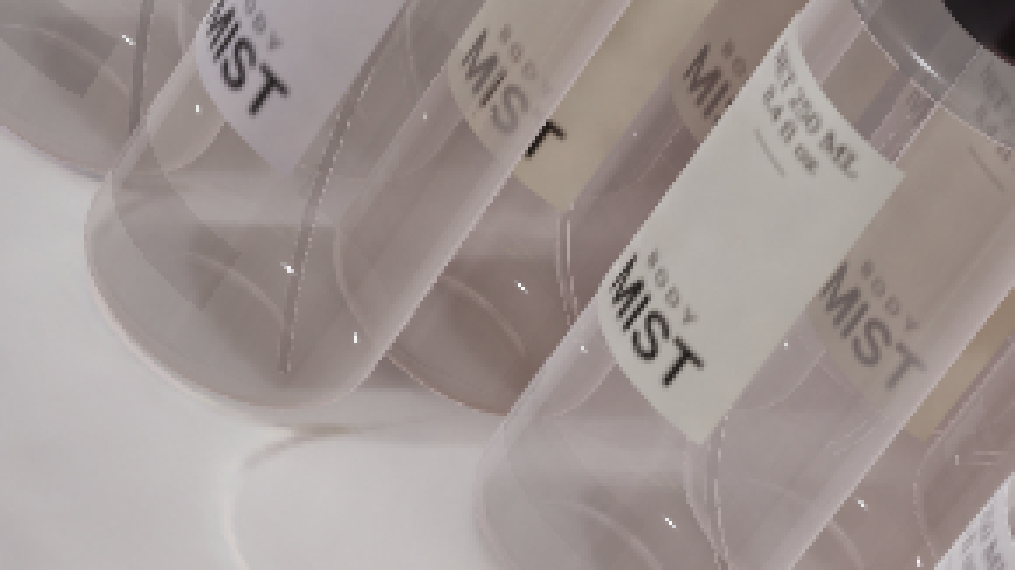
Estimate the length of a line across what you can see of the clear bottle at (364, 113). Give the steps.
Actual span ≈ 5.4 cm
Edge pixels: (211, 7), (492, 202)
Apparent span = √((492 - 211)² + (202 - 7)²) = 342 px
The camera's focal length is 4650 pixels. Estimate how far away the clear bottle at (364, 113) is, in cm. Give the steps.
Distance = focal length · actual span / apparent span = 4650 · 5.4 / 342 = 73.4 cm
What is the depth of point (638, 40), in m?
0.764
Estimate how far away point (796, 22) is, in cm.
74.1
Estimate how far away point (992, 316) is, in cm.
78.7
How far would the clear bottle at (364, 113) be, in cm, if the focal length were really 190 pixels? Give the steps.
Distance = focal length · actual span / apparent span = 190 · 5.4 / 342 = 3.0 cm
